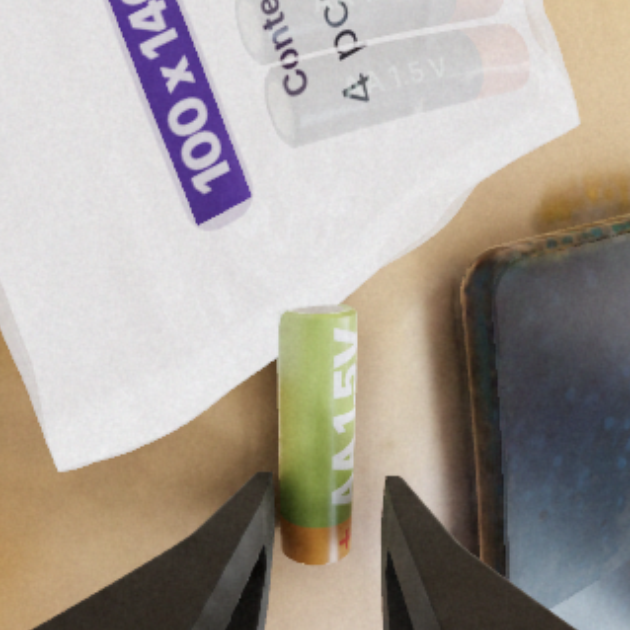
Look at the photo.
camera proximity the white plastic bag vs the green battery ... white plastic bag
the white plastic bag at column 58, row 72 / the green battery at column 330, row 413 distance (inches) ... 2.8
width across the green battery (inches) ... 0.6
